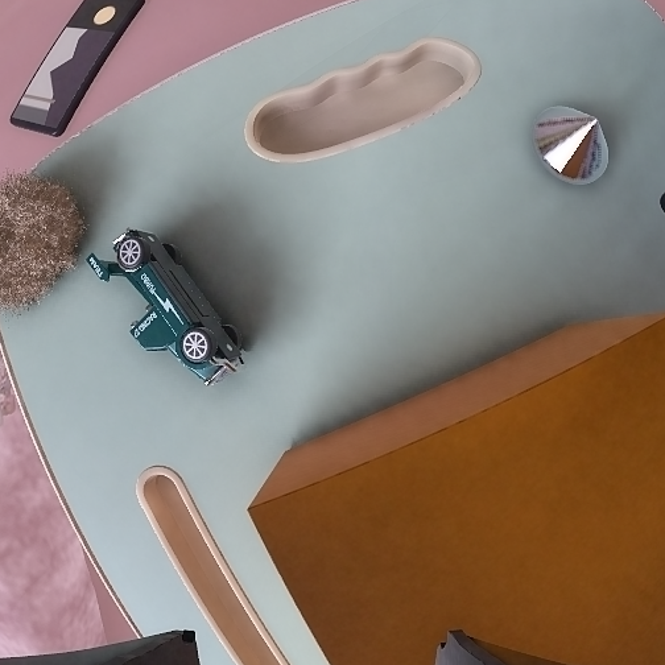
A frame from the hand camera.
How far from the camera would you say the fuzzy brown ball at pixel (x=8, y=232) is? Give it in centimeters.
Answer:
It's roughly 16.9 cm from the lens.
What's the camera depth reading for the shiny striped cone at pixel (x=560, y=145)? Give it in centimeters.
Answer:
The shiny striped cone at pixel (x=560, y=145) sits about 16.5 cm away.
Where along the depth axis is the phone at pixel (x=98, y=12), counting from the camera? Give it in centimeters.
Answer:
Around 33.4 cm.
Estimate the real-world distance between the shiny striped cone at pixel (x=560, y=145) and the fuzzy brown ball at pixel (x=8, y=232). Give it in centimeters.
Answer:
Close to 23.7 cm.
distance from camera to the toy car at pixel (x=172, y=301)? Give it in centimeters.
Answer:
Roughly 15.3 cm.
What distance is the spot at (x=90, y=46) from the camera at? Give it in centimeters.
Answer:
I'd say 33.2 cm.
